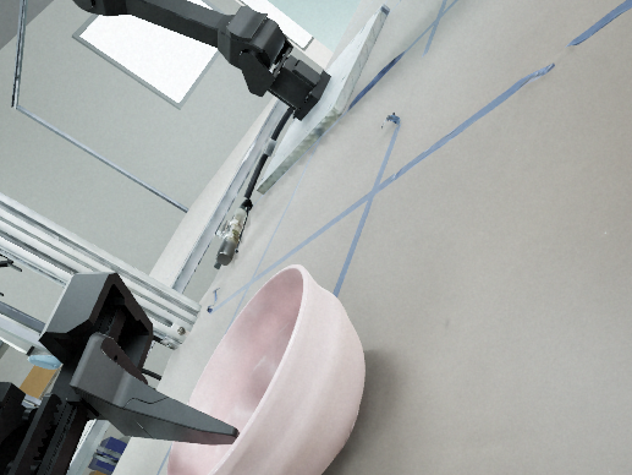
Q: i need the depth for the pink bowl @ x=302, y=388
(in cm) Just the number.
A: 21.3
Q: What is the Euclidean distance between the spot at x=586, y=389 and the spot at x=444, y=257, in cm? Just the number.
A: 12.1
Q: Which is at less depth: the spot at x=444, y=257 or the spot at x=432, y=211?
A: spot at x=444, y=257
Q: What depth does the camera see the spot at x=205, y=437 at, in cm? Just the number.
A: 24.1
